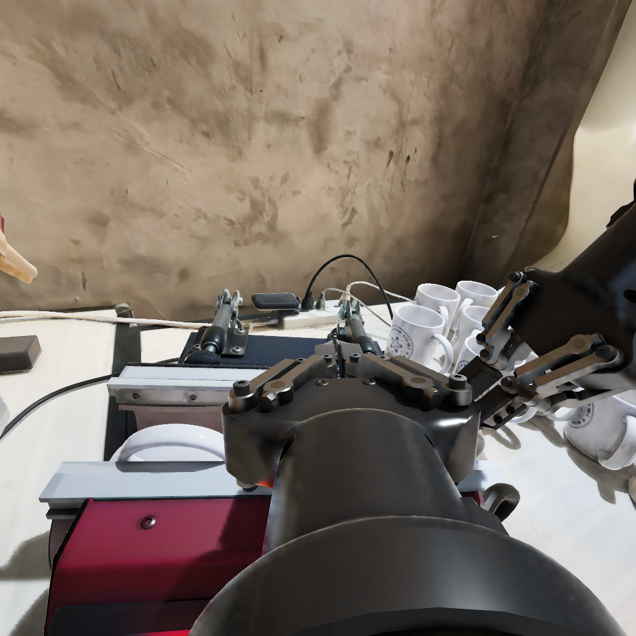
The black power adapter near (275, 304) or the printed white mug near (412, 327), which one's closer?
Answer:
That would be the printed white mug.
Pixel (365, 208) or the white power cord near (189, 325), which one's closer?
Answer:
That would be the white power cord near (189, 325).
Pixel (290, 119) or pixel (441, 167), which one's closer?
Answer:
That would be pixel (290, 119).
